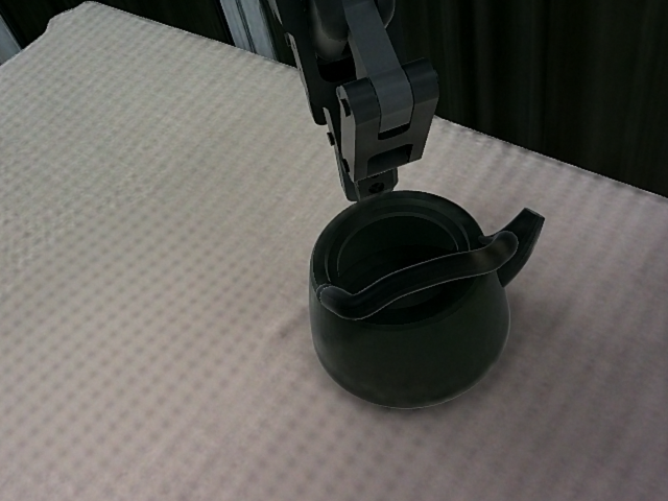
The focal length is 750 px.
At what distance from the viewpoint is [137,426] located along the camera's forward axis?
1.221ft

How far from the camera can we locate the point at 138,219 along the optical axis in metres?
0.464

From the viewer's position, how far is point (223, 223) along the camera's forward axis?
44.8cm

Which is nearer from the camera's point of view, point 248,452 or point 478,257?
point 478,257

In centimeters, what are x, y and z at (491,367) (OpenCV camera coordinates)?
(7.3, 5.4, 34.5)

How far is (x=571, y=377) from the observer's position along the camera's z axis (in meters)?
0.346

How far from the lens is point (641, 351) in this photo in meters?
0.347

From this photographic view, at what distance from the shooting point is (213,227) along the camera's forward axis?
448 millimetres

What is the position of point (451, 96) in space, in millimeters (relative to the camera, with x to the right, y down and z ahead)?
(117, -153, 741)

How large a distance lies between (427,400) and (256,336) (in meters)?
0.102

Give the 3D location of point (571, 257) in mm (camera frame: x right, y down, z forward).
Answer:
(123, 4, 387)

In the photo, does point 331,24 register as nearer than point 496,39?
Yes

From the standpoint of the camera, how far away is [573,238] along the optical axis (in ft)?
1.293

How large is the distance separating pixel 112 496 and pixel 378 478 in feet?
0.415

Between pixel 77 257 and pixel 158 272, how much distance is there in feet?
0.190

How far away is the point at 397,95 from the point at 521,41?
0.482 m

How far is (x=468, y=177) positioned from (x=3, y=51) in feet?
3.096

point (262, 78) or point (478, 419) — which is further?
point (262, 78)

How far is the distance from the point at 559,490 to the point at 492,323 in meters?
0.075

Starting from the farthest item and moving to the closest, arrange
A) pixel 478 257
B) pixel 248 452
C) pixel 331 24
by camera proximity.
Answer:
pixel 248 452 → pixel 478 257 → pixel 331 24

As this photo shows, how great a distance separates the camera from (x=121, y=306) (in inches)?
16.65

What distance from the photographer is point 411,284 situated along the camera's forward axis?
0.831 ft

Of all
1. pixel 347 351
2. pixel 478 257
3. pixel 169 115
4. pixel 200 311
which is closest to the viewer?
pixel 478 257
